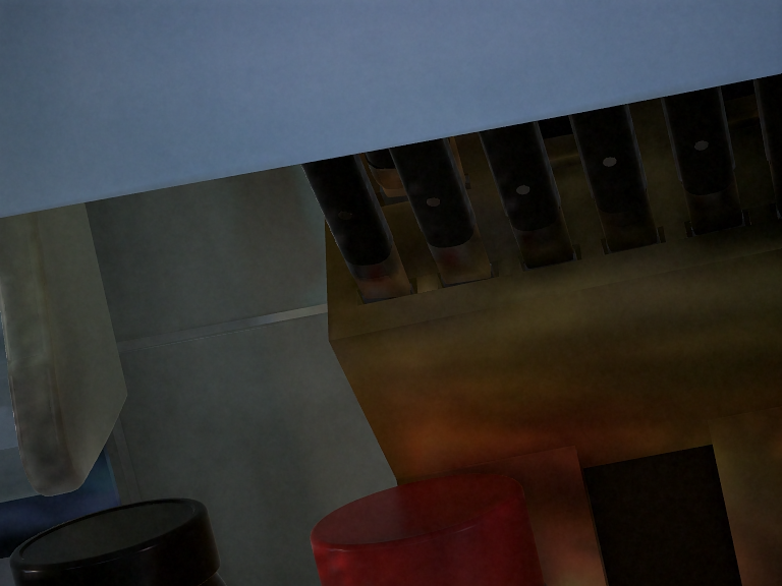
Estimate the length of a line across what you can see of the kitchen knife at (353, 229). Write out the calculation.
Real size ~ 1.0 cm
Endpoints: (334, 238), (384, 217)
Size in the image = sqrt((384 - 334)**2 + (238 - 217)**2) = 54 px
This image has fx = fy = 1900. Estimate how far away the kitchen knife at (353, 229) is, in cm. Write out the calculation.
Distance from the camera = focal length * real size / size in the image = 1900 * 1.0 / 54 = 35.2 cm
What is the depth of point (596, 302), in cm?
35.7
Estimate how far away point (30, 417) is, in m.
0.527
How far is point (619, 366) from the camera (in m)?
0.373
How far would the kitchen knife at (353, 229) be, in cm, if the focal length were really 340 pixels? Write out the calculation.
Distance from the camera = focal length * real size / size in the image = 340 * 1.0 / 54 = 6.3 cm
